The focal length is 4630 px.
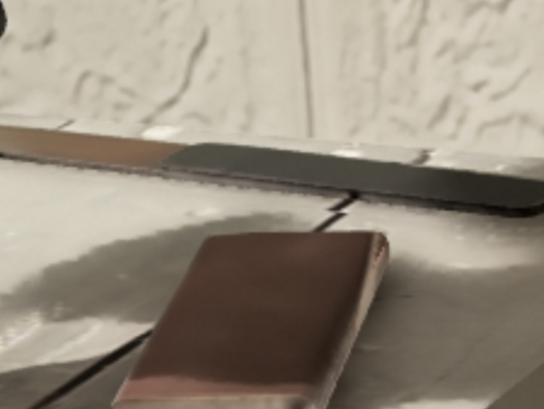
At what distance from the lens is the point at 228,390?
0.81 meters

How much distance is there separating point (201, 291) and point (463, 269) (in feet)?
0.19

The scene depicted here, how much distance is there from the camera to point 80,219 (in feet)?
3.09

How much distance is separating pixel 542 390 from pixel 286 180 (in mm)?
121

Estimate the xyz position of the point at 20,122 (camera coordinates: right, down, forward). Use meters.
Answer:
(-0.055, -0.018, 1.012)

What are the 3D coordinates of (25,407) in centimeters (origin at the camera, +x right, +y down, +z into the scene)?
(-4.5, 3.7, 83.8)

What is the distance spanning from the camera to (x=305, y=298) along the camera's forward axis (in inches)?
33.81

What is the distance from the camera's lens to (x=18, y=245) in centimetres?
92.9

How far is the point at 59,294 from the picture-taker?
898 millimetres

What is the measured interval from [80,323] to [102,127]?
0.13 m

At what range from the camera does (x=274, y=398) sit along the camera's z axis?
809 mm

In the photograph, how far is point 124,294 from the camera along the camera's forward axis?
895mm

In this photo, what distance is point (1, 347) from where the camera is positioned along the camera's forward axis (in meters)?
0.87

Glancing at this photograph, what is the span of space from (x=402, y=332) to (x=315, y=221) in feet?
0.24

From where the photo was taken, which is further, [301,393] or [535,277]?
[535,277]
